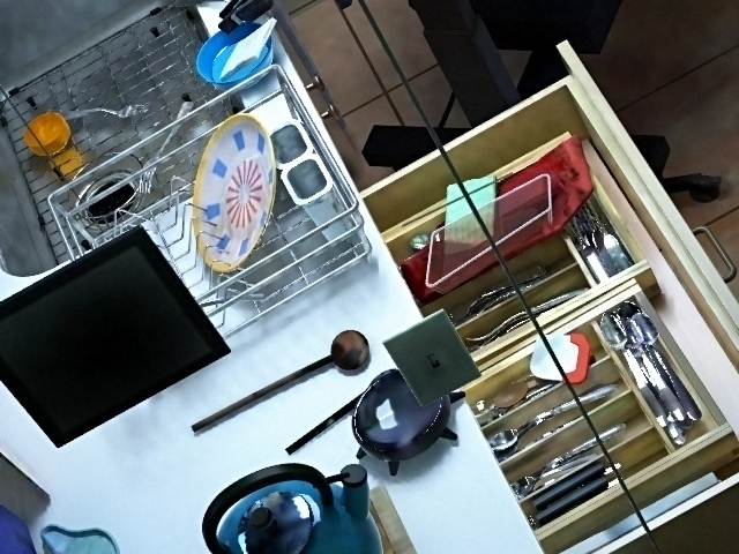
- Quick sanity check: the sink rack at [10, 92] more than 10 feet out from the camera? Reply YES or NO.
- YES
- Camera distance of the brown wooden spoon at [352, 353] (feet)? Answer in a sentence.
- From the lens, the brown wooden spoon at [352, 353] is about 10.7 feet away.
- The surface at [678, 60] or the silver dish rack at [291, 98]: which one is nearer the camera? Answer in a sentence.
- Of the surface at [678, 60] and the silver dish rack at [291, 98], the lower depth value goes to the silver dish rack at [291, 98].
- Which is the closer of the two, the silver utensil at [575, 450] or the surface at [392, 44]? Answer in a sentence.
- Between the silver utensil at [575, 450] and the surface at [392, 44], the one that comes first in depth is the silver utensil at [575, 450].
